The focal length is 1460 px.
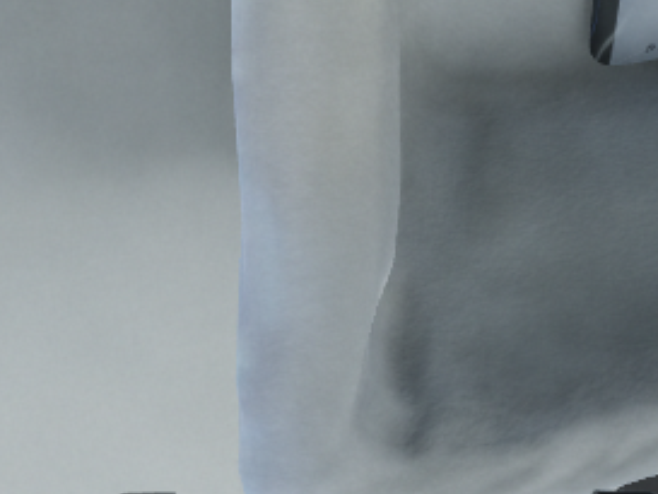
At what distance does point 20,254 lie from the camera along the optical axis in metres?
0.292

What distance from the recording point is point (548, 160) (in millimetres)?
269

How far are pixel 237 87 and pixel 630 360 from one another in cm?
8.8

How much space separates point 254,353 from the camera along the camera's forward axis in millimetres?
207

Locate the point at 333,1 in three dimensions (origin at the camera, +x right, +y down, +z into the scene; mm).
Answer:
(1, -30, 176)

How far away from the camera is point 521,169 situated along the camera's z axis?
0.267 meters

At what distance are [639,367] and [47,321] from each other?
12.7cm

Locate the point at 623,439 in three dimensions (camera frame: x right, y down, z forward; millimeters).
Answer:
(46, 30, 232)

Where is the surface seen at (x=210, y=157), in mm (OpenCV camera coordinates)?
(-23, -18, 289)

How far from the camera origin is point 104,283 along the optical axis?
0.985 feet

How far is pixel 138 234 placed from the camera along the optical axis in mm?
295

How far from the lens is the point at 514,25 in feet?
0.905

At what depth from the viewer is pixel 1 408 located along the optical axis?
313 millimetres

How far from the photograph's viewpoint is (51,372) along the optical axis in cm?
31.0
